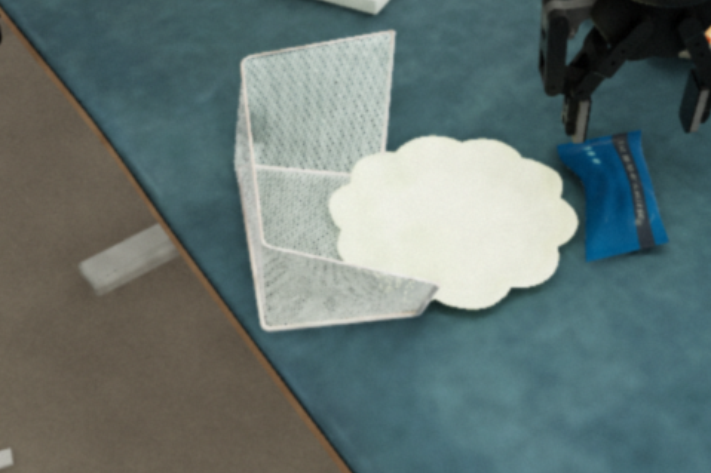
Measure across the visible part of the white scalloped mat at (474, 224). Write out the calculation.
True size ≈ 16.9 cm
Opposite edges: (353, 170), (558, 263)
Apparent size = √((558 − 353)² + (263 − 170)²) = 225 px
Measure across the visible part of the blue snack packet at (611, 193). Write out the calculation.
True size ≈ 4.8 cm
Opposite edges: (585, 200), (651, 183)
Apparent size = √((651 − 585)² + (200 − 183)²) = 68 px
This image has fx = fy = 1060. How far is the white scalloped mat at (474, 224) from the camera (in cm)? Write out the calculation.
Distance from the camera = focal length × true size ÷ apparent size = 1060 × 16.9 ÷ 225 = 79.6 cm
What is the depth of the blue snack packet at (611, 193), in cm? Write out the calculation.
Distance from the camera = focal length × true size ÷ apparent size = 1060 × 4.8 ÷ 68 = 74.8 cm
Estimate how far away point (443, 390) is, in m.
0.68
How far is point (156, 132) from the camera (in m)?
0.85
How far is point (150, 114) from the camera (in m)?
0.86
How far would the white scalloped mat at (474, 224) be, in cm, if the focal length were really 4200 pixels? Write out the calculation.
Distance from the camera = focal length × true size ÷ apparent size = 4200 × 16.9 ÷ 225 = 315.5 cm
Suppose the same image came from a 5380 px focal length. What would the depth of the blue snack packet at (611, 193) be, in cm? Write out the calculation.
Distance from the camera = focal length × true size ÷ apparent size = 5380 × 4.8 ÷ 68 = 379.8 cm
